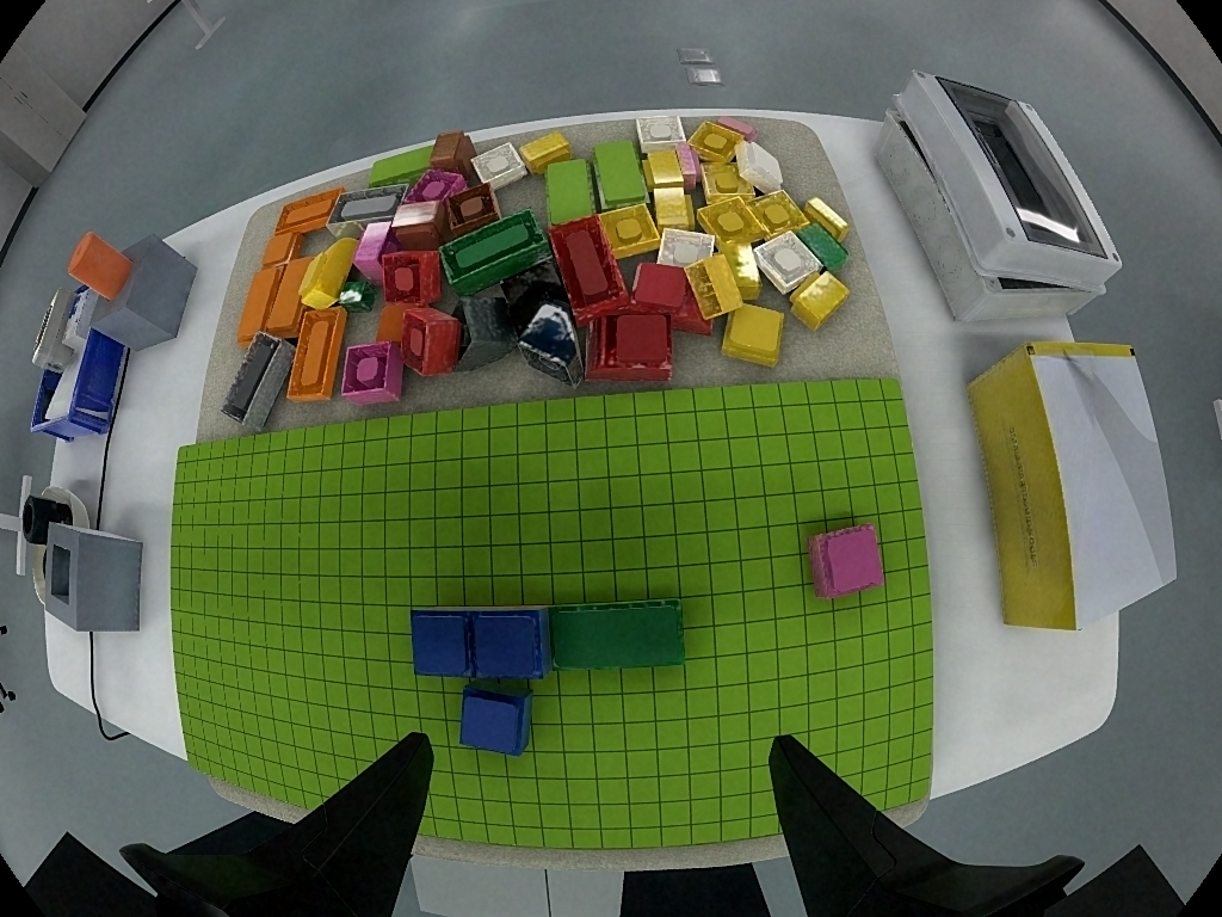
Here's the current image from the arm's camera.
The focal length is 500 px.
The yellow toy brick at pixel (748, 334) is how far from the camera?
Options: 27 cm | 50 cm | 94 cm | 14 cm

27 cm

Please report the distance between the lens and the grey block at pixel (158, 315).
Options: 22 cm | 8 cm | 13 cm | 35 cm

35 cm

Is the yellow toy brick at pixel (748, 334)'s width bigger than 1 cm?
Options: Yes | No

Yes

